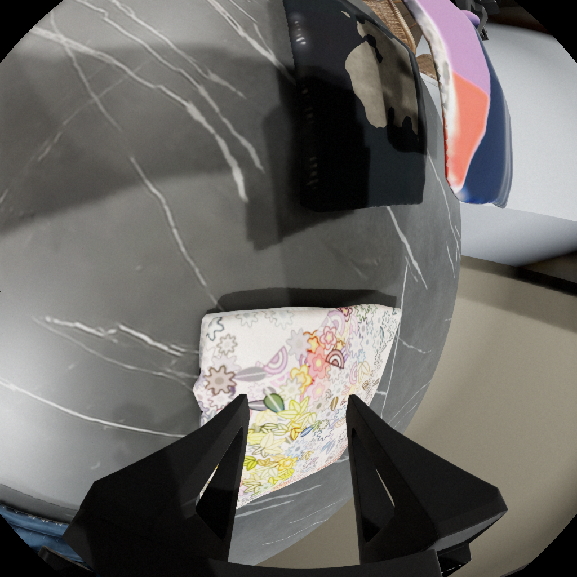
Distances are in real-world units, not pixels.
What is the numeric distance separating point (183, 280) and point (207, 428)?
132mm

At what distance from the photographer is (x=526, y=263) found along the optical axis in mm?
873

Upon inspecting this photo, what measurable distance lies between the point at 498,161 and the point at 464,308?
128.9 cm

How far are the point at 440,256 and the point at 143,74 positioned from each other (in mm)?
565

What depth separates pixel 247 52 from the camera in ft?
0.491

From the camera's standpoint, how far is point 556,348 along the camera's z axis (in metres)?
0.667

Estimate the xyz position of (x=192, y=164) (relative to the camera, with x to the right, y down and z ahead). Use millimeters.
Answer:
(-70, -90, 159)

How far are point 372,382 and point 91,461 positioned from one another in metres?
0.366

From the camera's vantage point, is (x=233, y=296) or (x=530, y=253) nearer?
(x=233, y=296)

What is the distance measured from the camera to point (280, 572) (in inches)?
0.83

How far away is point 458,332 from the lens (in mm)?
1089

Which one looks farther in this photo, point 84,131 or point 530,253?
point 530,253

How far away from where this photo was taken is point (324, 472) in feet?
1.319

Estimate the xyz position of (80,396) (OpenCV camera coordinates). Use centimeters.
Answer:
(-16.5, 8.6, 13.8)

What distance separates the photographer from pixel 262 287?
0.727ft

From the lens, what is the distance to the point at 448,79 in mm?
81

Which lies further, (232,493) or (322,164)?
(322,164)
